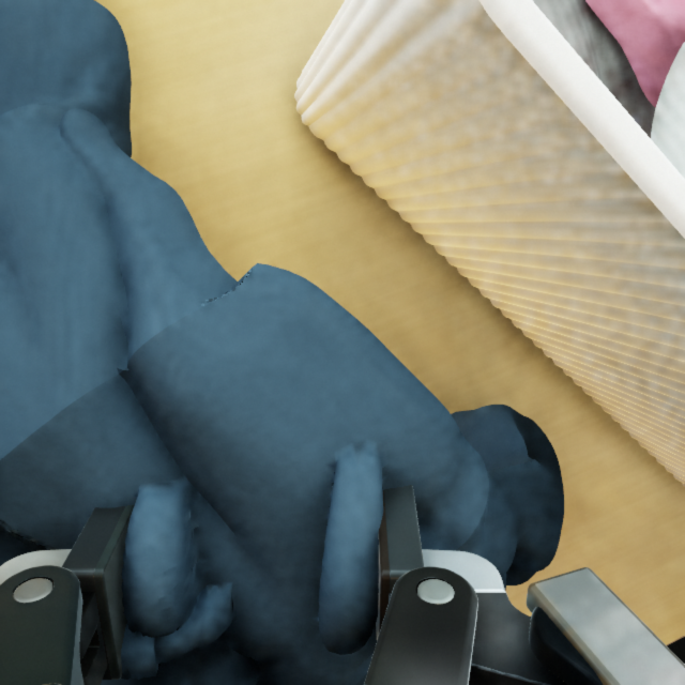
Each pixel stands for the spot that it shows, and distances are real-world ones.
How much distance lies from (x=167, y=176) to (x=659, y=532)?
0.25 meters

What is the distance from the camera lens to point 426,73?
139 millimetres

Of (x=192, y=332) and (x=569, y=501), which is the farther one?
(x=569, y=501)

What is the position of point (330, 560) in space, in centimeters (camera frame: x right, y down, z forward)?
(-0.2, 3.5, 11.4)

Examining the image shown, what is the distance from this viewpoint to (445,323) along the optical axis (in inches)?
10.72

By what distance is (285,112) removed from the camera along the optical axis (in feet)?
0.81

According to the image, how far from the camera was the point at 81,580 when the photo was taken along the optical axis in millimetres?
107

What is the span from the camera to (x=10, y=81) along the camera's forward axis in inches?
6.99

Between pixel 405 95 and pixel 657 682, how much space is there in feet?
0.39

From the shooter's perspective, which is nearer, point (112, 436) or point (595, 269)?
point (112, 436)

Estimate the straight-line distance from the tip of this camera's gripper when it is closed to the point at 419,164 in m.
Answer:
0.10

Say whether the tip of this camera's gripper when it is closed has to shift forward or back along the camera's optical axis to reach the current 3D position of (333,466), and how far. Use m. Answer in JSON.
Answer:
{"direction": "back", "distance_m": 0.025}

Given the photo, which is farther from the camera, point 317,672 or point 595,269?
point 595,269

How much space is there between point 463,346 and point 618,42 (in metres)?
0.12

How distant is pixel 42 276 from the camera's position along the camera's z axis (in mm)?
126

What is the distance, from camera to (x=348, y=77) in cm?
17.5

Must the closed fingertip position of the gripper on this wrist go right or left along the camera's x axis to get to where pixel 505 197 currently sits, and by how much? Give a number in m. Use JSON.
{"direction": "right", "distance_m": 0.052}

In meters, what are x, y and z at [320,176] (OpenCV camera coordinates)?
(-0.008, -0.059, 0.252)

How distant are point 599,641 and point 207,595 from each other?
0.220ft

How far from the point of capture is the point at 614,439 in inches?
11.77

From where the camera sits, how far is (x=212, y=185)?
244 millimetres

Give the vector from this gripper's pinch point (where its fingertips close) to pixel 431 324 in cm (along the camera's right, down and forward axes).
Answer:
(4.9, -3.7, 12.4)

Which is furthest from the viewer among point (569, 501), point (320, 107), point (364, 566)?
point (569, 501)

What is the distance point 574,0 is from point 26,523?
21.9 centimetres

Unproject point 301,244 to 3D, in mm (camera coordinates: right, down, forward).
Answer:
(-15, -35, 254)

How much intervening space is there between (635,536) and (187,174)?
236 mm

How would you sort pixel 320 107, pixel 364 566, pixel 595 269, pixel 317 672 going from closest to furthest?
pixel 364 566
pixel 317 672
pixel 595 269
pixel 320 107
